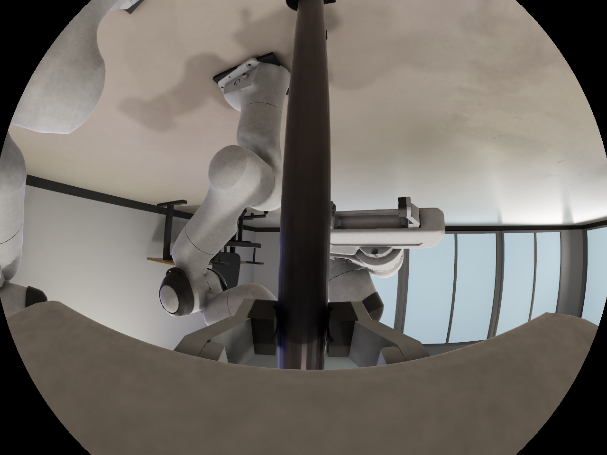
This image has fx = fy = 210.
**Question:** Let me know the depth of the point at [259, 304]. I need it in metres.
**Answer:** Around 0.078 m

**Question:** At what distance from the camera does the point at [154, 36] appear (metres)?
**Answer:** Around 0.288 m

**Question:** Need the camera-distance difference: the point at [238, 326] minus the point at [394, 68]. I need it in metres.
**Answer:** Around -0.380 m

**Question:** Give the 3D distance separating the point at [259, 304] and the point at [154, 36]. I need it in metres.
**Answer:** Around 0.657 m

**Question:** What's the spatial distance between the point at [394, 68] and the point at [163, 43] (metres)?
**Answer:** Around 0.626 m

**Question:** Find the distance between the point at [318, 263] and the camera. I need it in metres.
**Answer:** Around 0.076 m

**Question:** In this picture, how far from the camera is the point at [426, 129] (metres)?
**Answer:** Around 0.714 m

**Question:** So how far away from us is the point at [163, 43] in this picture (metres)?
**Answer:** Around 0.323 m

